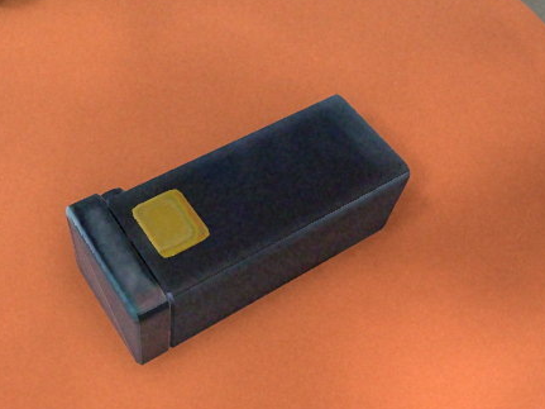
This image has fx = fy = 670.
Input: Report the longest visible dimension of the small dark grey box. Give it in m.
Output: 0.070 metres
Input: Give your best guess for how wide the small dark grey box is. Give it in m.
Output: 0.034 metres
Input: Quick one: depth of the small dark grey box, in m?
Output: 0.133 metres
